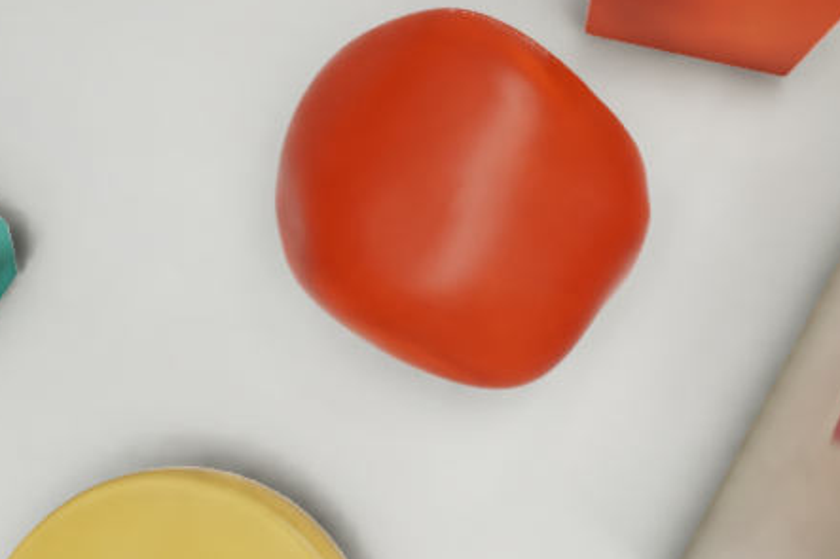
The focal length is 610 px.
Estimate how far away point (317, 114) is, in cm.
8.3
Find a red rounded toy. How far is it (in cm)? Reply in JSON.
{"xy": [404, 180], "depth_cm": 7.7}
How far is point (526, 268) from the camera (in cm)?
7.9
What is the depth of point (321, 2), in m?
0.13
